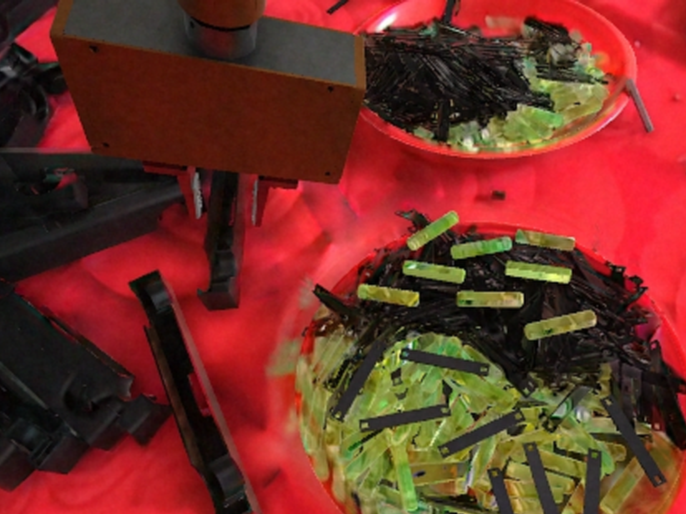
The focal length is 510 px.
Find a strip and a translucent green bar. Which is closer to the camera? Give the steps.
Strip: pixel (544, 496), depth ≈ 27.7 cm
Translucent green bar: pixel (449, 272), depth ≈ 31.0 cm
Compare the depths: 27.7 < 31.0
Closer: strip
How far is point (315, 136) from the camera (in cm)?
30.7
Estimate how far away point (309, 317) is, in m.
0.379
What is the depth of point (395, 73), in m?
0.444
